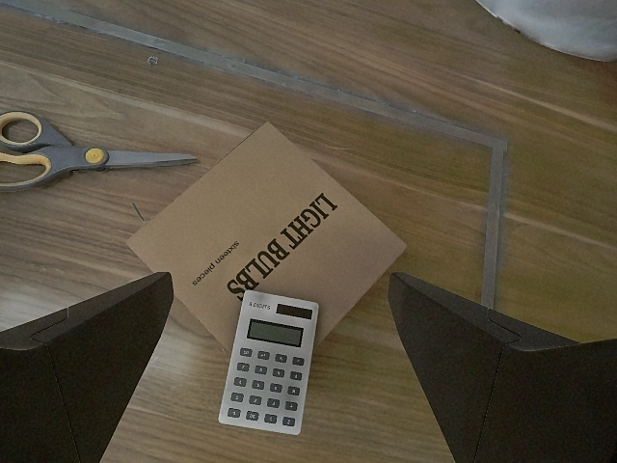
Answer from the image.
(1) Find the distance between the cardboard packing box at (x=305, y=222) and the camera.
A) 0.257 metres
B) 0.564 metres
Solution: A
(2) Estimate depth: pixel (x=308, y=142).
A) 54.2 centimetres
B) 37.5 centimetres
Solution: B
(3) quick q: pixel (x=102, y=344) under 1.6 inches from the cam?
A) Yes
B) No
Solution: B
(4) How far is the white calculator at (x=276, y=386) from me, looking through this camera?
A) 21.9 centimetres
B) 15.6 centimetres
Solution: A
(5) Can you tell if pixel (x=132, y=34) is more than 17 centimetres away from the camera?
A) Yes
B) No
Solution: A
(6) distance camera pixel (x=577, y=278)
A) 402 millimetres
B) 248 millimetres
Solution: A
